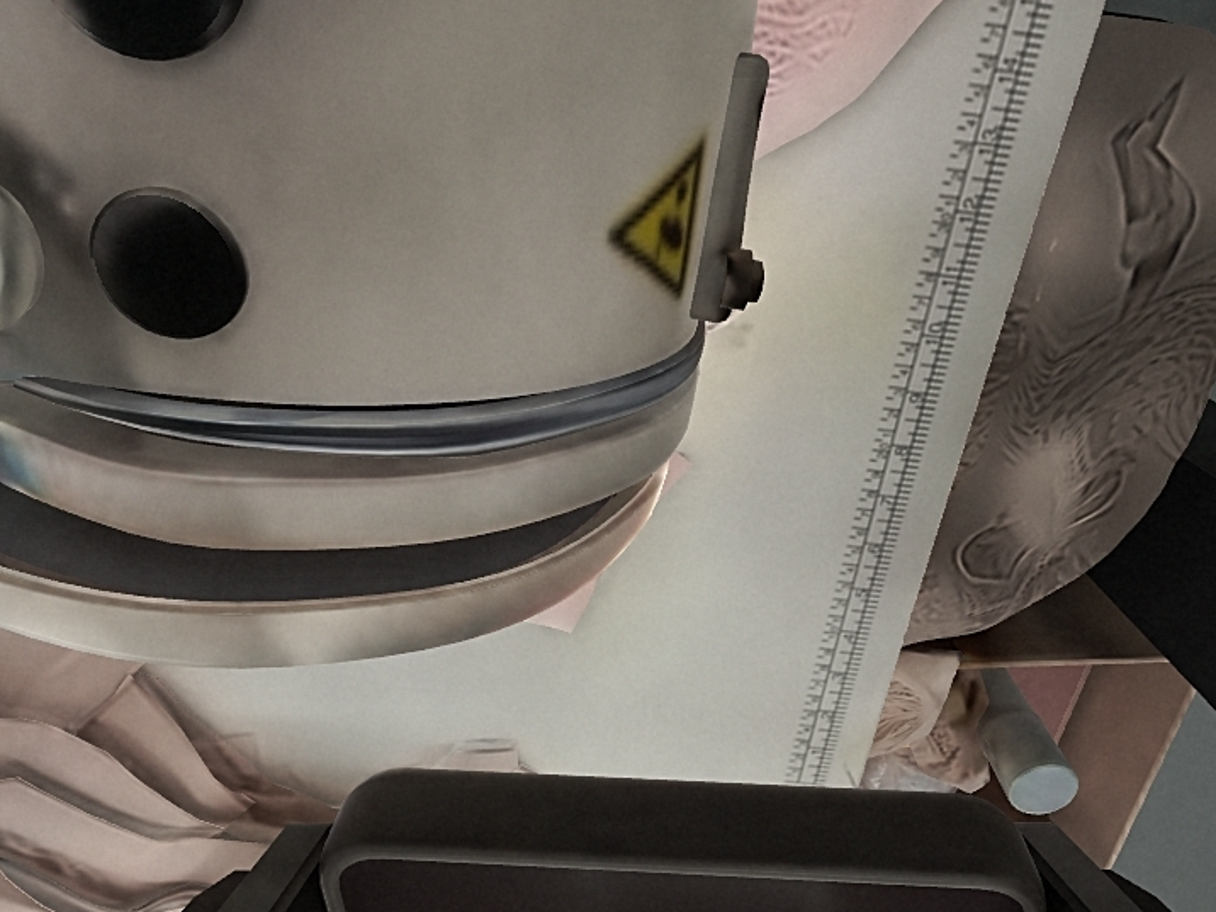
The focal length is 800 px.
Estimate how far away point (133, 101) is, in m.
0.073
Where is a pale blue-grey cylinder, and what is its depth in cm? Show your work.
Position in the image: (1028, 766)
Opposite edges: (986, 758), (1042, 723)
Apparent size = sqrt((1042 - 986)^2 + (758 - 723)^2) = 66 px
Physical size ≈ 6.2 cm
Distance from the camera = focal length * physical size / apparent size = 800 * 6.2 / 66 = 75.2 cm
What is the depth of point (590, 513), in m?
0.126
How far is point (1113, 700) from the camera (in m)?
0.873
